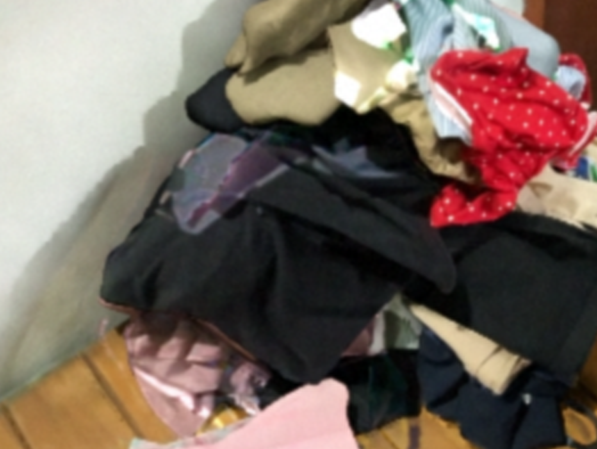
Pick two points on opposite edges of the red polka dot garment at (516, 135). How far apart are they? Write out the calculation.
Actual span: about 15.8 cm
Opposite edges: (516, 48), (516, 199)
Apparent span = 199 - 48 = 151 px
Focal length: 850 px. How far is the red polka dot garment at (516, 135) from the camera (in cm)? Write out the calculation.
Distance = focal length * actual span / apparent span = 850 * 15.8 / 151 = 88.9 cm
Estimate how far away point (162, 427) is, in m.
0.944
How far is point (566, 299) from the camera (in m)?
0.915
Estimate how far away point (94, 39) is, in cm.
80.8
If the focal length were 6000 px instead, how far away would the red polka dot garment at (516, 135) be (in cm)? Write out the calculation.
Distance = focal length * actual span / apparent span = 6000 * 15.8 / 151 = 627.8 cm
